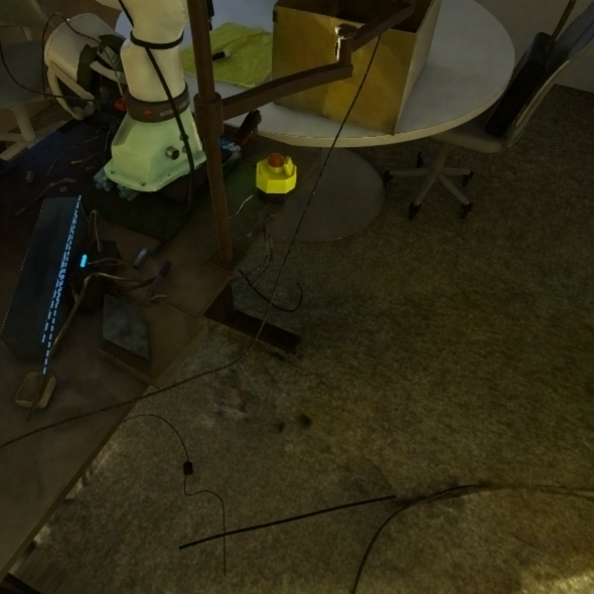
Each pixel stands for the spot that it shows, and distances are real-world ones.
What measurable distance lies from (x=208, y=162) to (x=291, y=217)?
1.39 m

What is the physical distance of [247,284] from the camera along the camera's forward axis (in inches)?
75.42

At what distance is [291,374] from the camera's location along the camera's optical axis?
1678mm

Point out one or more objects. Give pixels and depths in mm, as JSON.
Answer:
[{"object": "long dark grey box", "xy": [46, 318], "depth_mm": 775}, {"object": "black bag", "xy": [500, 123], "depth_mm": 1745}, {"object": "small rounded block", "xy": [28, 387], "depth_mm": 745}, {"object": "chair", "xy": [474, 137], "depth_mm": 1791}, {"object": "stop button", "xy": [279, 183], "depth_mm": 1016}]

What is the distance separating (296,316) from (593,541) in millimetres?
1132

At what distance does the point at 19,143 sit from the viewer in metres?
2.16

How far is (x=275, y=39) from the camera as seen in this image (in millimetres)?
1254

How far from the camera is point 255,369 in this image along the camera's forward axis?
5.520 feet

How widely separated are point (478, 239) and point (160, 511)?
5.315 feet

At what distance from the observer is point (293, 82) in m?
0.76

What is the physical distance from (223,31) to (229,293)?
2.877 ft

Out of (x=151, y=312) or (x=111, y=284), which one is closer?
(x=151, y=312)

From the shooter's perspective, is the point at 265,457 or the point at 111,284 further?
the point at 265,457

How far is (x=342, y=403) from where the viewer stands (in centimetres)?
161.7

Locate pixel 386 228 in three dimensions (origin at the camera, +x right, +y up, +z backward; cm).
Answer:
(38.7, 29.9, -214.2)

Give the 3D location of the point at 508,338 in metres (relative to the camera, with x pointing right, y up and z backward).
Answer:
(0.777, -0.153, -1.801)

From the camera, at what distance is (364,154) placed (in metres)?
2.47

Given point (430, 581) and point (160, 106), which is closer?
point (160, 106)
